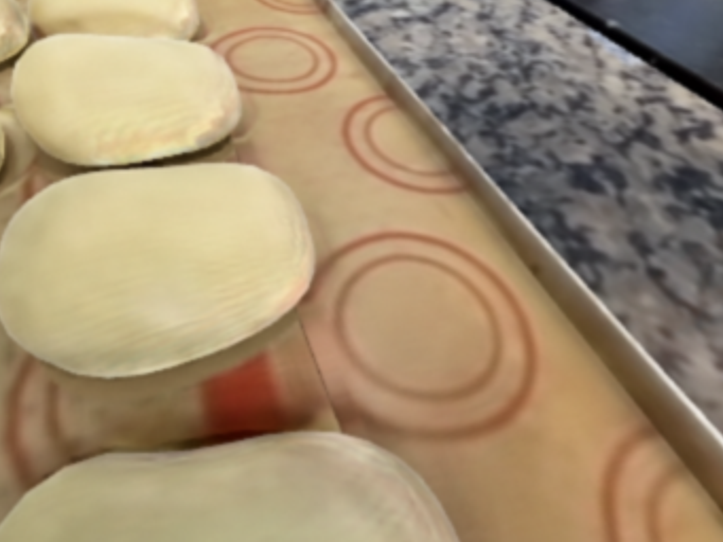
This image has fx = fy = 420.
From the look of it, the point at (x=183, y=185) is 6.7 cm from the camera.
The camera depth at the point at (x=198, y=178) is 7.0 cm.
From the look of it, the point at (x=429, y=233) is 11.0 cm from the camera.
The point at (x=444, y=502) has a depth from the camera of 7.9 cm.
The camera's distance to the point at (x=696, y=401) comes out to 10.7 cm.
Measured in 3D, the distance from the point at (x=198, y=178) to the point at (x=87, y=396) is 4.6 cm.
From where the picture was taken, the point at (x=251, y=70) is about 13.4 cm away.
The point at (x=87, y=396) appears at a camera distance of 7.1 cm.
